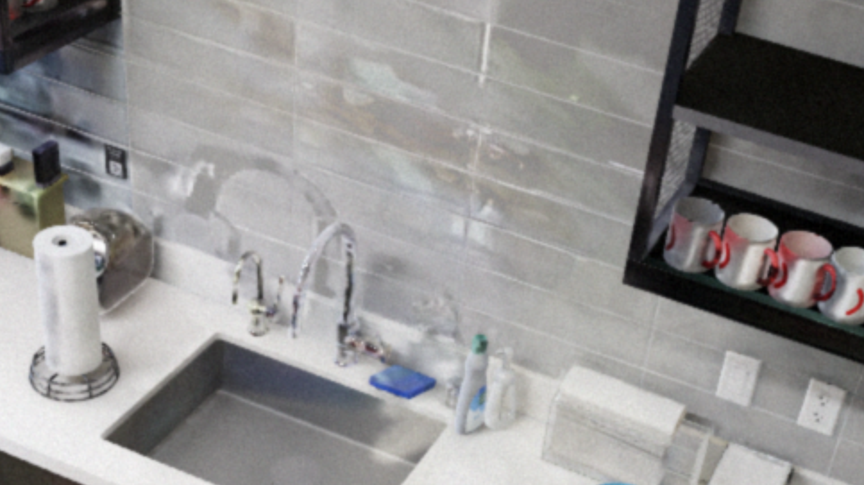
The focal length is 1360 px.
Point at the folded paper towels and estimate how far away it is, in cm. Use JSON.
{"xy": [648, 403], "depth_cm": 263.3}
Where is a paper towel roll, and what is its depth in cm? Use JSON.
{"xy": [76, 339], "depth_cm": 266.0}
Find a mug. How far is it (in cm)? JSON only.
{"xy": [800, 285], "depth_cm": 210.2}
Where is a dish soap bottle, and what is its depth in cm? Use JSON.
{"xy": [471, 396], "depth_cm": 272.0}
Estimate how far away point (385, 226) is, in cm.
276.6
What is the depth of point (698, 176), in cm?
240.4
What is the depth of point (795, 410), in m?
2.614
